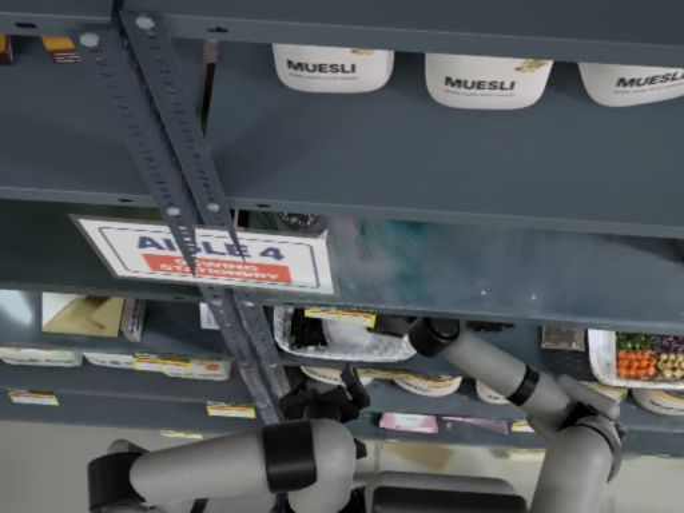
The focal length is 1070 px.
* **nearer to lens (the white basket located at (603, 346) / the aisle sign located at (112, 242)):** aisle sign
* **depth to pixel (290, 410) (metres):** 1.69
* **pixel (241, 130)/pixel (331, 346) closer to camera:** pixel (241, 130)
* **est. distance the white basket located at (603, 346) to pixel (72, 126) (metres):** 1.07
